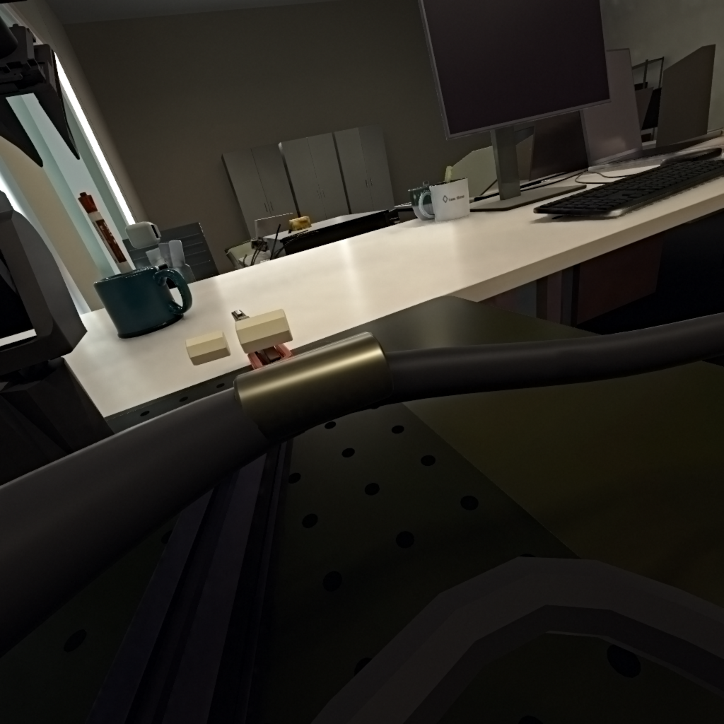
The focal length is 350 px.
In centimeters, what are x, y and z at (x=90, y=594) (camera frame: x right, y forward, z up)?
(-9.3, 12.0, -7.9)

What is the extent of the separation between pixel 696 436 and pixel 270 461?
0.546 ft

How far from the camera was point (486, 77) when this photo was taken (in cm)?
82.8

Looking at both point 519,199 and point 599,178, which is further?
point 599,178

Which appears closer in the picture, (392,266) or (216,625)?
(216,625)

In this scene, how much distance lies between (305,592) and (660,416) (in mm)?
161

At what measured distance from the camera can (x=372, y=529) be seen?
4.67 inches

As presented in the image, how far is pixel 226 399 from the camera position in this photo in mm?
38

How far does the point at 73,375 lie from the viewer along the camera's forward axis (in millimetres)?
163

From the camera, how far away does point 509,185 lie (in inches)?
40.44

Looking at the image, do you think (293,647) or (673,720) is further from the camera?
(293,647)

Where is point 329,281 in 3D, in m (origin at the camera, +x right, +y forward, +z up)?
(-0.056, 0.616, 0.142)

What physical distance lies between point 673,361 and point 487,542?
0.070 m

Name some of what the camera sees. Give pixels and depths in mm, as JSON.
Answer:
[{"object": "white mug", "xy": [447, 206], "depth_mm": 939}, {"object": "dark teal mug", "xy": [131, 313], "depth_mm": 542}, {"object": "black keyboard", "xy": [655, 186], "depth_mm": 644}, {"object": "monitor", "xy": [512, 66], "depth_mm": 841}]

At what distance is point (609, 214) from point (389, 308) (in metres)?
0.436

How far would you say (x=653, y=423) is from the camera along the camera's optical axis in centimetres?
15.0

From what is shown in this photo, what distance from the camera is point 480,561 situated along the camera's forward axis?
10.1 cm

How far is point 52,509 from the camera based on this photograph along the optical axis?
22 mm
